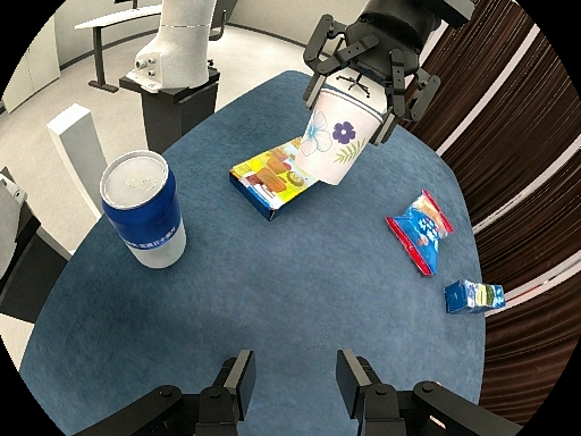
Shift needed to aim at the paper cup at column 334, row 117, excluding any forward motion? (Unit: cm) No need to be exact. Spell it out.
Answer: Right: three centimetres, then up: eighteen centimetres
remaining TCP advance to the long blue box at column 478, row 294? (Unit: cm) No need to be exact. Spell it out.
Answer: Nineteen centimetres
Please report the up or down distance, in the wrist camera image, between the gripper's pointing line and the point at column 402, row 89. (Unit: cm) No need to be exact. Spell it out.
Answer: Up: twenty-one centimetres
How far is the paper cup at column 334, row 117 beyond where the jaws currently end, along the gripper axis? (Unit: cm) No need to be exact. Spell it out.
Answer: Six centimetres
